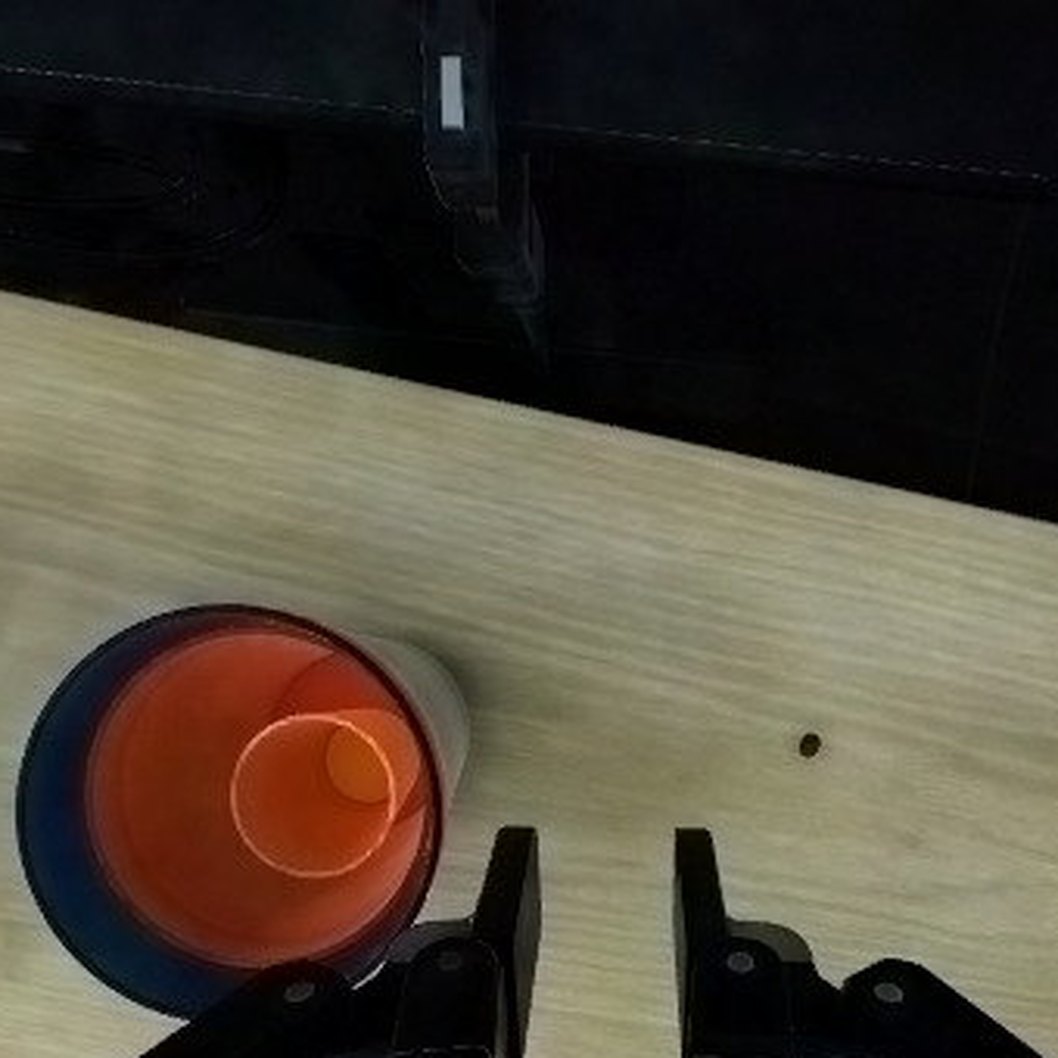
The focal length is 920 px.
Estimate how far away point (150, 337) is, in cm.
29.6
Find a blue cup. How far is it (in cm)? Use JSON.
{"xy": [57, 767], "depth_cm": 19.3}
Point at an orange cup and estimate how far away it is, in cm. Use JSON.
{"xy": [331, 788], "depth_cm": 27.8}
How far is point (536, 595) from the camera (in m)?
0.303
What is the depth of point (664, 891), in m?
0.309
